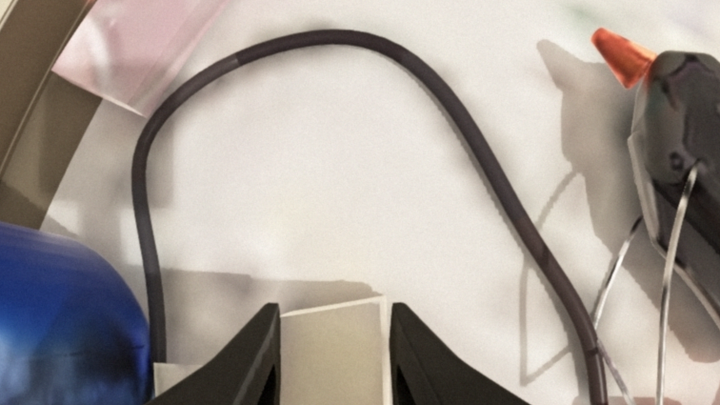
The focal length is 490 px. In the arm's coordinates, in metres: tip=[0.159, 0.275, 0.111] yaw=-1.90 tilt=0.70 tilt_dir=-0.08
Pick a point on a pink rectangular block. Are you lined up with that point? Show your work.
Pink rectangular block: pixel (129, 33)
Going straight down, the gripper lands at: (345, 319)
Offset right in the image ~ -0.071 m
Offset up in the image ~ 0.087 m
Image right, in the arm's axes = (cos(yaw), sin(yaw)) = (cos(-1.90), sin(-1.90)) = (-0.323, -0.946)
Image up, in the arm's axes = (-sin(yaw), cos(yaw)) = (0.946, -0.323)
Move = offset right * image right + offset up * image up = -0.071 * (-0.323, -0.946) + 0.087 * (0.946, -0.323) = (0.105, 0.039) m
Target = tip + move = (0.159, 0.275) + (0.105, 0.039) = (0.264, 0.314) m
Distance to move = sqrt(0.105**2 + 0.039**2) = 0.112 m
Lined up (within 0.02 m)? 0.112 >= 0.02, so no
